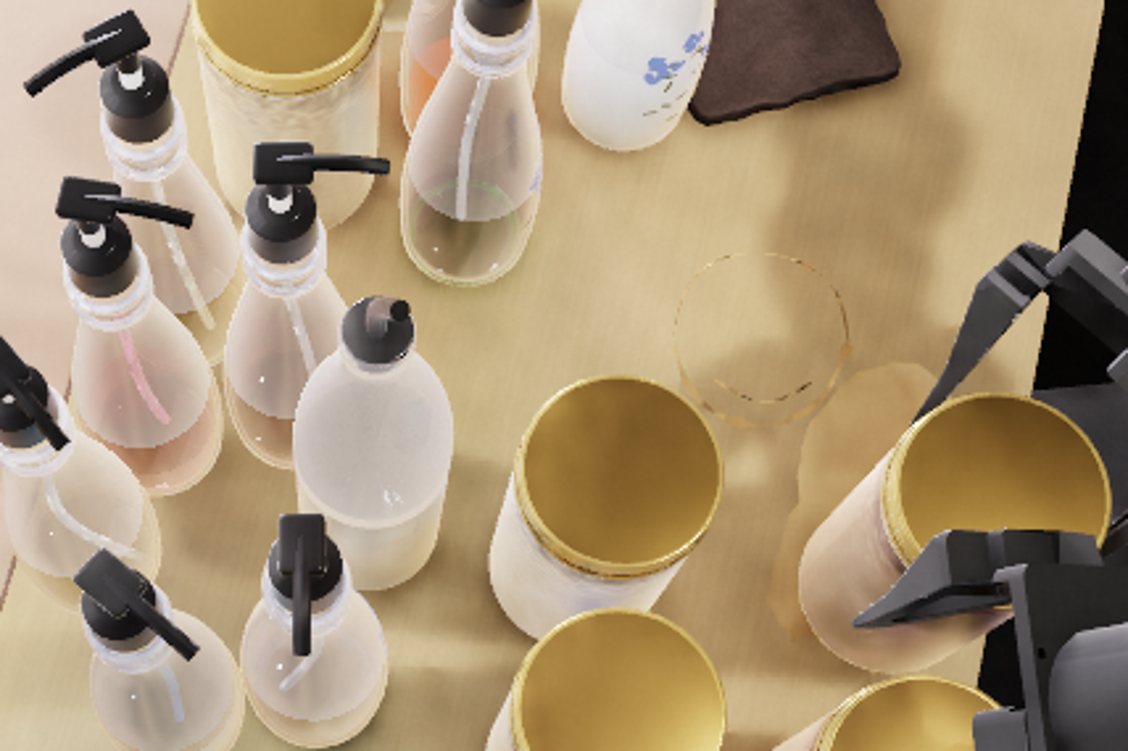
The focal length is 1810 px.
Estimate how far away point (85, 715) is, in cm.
93.3
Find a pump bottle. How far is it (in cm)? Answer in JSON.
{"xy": [159, 422], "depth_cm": 85.1}
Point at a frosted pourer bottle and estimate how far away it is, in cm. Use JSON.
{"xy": [391, 446], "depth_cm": 74.6}
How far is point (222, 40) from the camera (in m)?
0.831
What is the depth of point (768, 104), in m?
1.000
